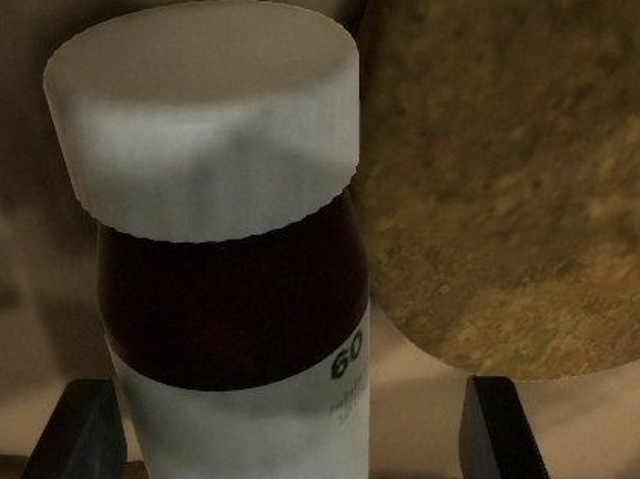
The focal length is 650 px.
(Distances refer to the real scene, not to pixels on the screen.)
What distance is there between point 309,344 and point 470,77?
0.202 ft

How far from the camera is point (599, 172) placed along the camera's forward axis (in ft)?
0.505

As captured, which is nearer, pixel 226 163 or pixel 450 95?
pixel 226 163

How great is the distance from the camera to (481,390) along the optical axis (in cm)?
10.9

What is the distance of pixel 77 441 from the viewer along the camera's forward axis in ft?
0.336

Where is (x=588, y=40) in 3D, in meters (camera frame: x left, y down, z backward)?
(-0.055, -0.040, -0.129)

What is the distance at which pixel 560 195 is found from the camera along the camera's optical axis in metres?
0.155

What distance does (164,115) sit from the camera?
0.076 metres

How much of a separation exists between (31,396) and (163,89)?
0.104m

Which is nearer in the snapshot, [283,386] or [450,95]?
[283,386]

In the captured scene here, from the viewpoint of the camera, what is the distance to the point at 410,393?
0.670ft

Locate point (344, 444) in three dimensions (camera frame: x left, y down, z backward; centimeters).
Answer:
(-0.5, 3.8, -12.4)

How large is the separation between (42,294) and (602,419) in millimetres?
215

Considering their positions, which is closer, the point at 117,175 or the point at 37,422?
the point at 117,175

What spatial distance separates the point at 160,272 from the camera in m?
0.094

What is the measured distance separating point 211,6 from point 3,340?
86 millimetres

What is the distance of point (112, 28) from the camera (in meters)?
0.099
